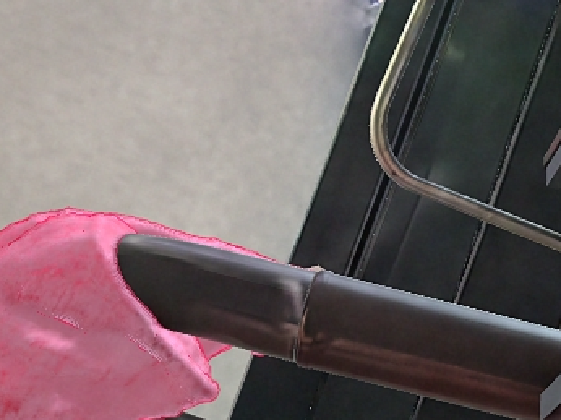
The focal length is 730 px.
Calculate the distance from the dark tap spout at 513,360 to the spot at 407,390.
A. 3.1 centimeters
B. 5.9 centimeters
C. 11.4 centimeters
A
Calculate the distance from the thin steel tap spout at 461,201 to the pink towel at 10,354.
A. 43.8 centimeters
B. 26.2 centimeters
B
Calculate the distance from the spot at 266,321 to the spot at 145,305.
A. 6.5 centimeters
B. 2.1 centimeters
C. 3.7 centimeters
C
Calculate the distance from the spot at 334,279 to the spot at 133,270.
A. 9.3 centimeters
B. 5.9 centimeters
B
